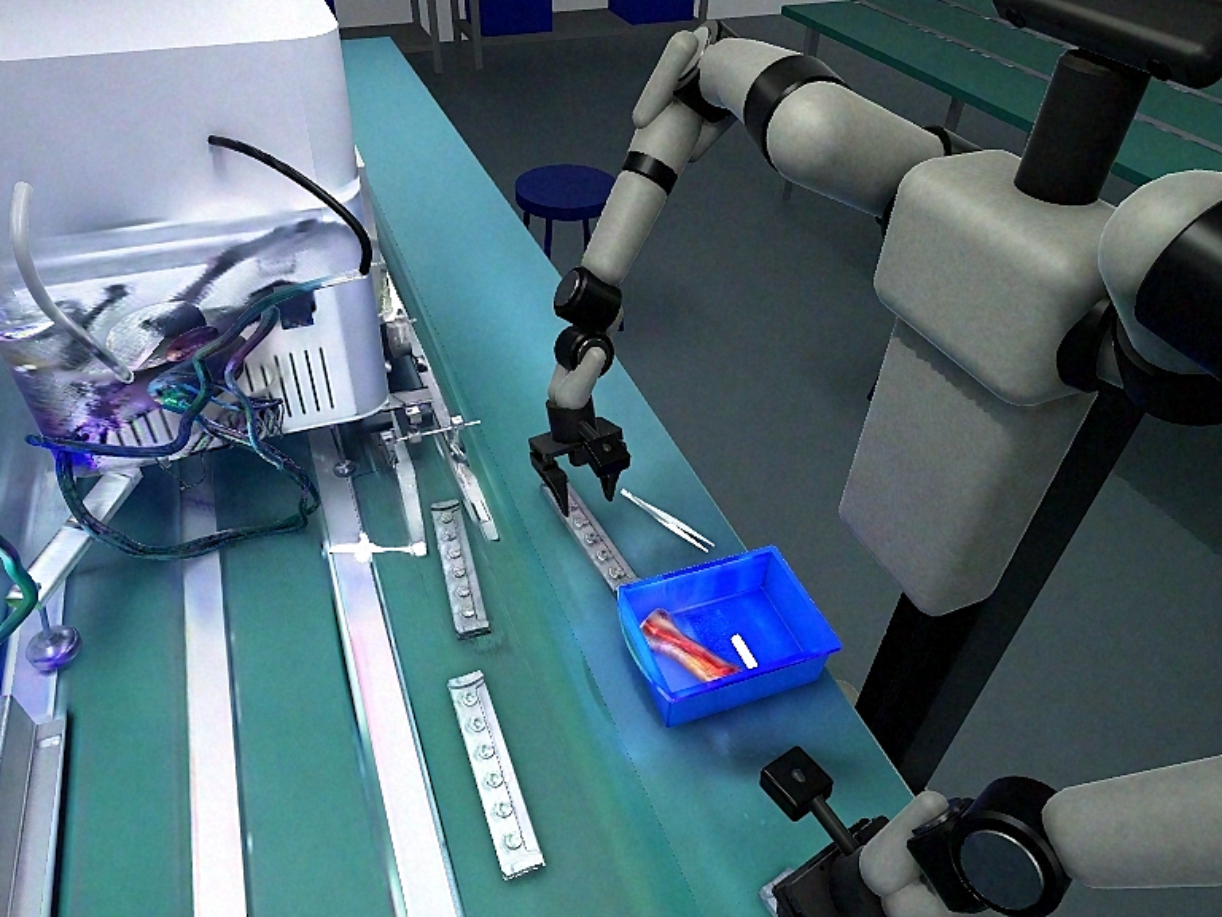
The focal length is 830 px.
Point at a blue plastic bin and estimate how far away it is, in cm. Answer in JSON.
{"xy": [723, 593], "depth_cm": 98.8}
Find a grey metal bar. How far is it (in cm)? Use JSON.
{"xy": [513, 836], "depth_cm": 76.9}
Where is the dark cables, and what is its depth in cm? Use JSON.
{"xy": [209, 386], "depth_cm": 86.8}
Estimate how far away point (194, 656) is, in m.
0.917
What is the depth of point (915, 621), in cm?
104.8
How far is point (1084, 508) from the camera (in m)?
0.871
